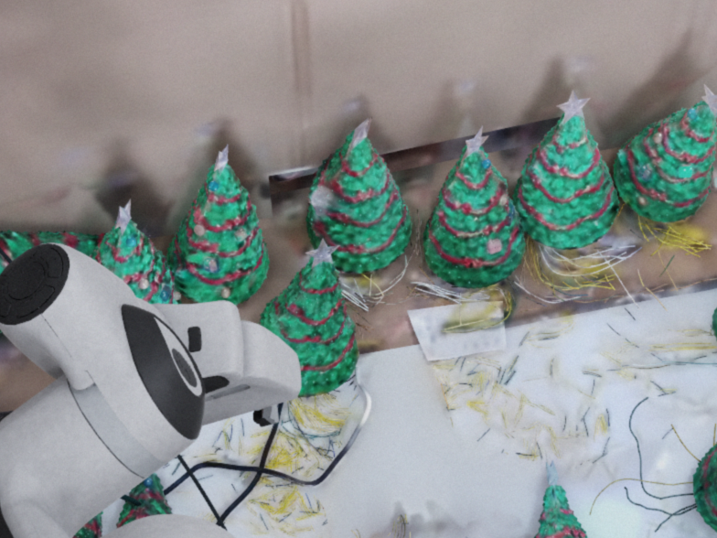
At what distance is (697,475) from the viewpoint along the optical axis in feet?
6.98

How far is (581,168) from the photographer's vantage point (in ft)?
7.14

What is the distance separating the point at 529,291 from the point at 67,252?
0.74m

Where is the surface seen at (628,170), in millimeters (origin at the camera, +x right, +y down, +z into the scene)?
(269, -98, 2250)

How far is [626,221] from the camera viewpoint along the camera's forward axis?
7.479 feet

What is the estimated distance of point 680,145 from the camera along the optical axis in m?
2.17

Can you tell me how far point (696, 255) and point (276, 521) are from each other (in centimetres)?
49.2

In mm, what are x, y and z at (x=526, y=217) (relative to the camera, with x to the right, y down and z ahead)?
(167, -52, 2253)

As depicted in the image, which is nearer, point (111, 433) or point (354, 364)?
point (111, 433)

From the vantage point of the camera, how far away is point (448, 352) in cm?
221.0

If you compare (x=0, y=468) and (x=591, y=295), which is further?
(x=591, y=295)

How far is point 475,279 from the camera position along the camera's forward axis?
87.63 inches

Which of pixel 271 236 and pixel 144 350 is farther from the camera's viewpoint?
pixel 271 236

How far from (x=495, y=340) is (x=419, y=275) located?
10.4 cm

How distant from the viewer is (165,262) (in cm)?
217.9

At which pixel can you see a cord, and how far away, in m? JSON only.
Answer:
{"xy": [272, 433], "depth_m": 2.168}

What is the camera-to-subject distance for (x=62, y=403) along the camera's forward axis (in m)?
1.59

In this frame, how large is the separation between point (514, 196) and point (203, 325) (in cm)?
63.5
